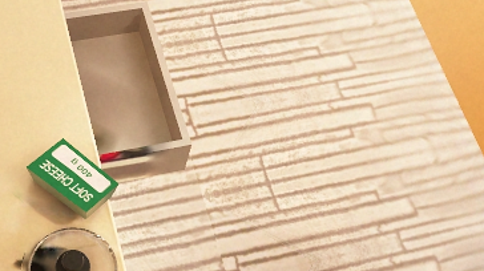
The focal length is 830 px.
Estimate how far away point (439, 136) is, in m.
2.78
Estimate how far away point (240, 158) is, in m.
2.63
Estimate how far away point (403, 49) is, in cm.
292.1
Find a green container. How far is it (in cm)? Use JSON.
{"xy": [80, 183], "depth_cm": 155.9}
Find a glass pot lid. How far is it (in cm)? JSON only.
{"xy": [84, 270], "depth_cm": 151.9}
